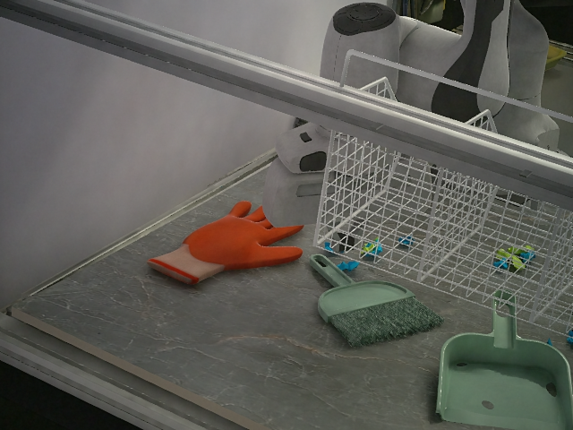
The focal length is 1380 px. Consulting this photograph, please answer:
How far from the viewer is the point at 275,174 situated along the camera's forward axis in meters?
1.577

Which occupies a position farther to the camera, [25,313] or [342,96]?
[25,313]

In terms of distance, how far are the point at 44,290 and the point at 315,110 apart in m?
0.544

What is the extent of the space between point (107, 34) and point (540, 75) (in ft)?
2.542

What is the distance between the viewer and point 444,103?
5.009 ft

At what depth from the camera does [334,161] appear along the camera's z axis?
1.551m

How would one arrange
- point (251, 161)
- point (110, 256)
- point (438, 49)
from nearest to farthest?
point (438, 49) < point (110, 256) < point (251, 161)

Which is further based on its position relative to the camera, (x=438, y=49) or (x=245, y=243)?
(x=245, y=243)

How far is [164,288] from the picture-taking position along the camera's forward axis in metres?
1.614

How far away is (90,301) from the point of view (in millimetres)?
1573

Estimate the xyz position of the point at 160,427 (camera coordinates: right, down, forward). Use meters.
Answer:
(-0.130, 0.220, 1.433)

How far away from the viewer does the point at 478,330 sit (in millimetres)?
1583

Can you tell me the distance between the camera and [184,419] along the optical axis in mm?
1412

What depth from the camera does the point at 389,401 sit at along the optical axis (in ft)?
4.734

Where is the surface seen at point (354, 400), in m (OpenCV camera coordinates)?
(0.071, 0.193, 1.439)

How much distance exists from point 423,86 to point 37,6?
46.1 cm

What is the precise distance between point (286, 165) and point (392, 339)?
22.9 cm

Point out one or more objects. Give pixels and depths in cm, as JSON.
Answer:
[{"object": "white wire basket", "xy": [392, 156], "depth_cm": 116.1}, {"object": "green dustpan", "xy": [513, 382], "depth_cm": 148.8}, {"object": "green brush", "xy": [372, 300], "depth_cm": 161.1}, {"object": "orange glove", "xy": [193, 260], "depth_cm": 165.2}]
